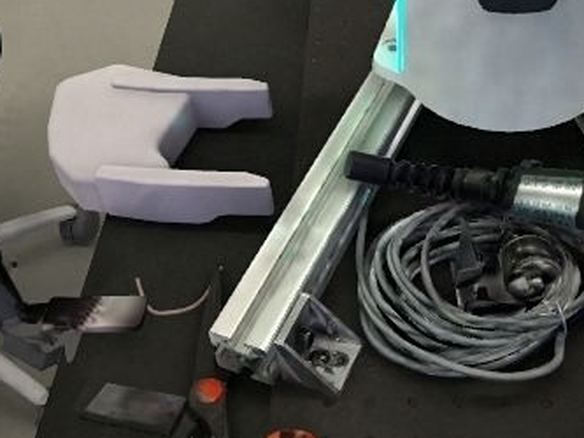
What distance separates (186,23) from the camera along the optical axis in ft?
2.68

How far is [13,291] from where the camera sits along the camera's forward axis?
58.6 cm

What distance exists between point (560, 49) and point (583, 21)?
0.02m

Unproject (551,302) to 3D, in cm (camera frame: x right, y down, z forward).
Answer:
(15.4, 4.9, 51.4)

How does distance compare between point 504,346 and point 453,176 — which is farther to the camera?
point 453,176

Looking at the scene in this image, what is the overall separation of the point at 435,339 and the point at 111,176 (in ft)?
0.84

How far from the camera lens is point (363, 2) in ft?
2.59

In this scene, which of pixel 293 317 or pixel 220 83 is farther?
pixel 220 83

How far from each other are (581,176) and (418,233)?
0.11 meters

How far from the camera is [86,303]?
23.28 inches

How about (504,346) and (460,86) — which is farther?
(460,86)

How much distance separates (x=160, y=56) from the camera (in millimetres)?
785

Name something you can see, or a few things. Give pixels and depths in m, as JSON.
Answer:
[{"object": "coiled grey cable", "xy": [407, 230], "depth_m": 0.564}, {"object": "pale u-shaped block", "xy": [148, 121], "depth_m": 0.664}, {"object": "scissors", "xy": [216, 398], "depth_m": 0.524}]

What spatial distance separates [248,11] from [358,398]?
438mm

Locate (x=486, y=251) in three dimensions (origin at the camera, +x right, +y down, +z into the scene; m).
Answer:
(0.129, 0.021, 0.575)

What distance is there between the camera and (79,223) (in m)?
1.53

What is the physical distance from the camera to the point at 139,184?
2.017 feet

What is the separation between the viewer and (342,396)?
518mm
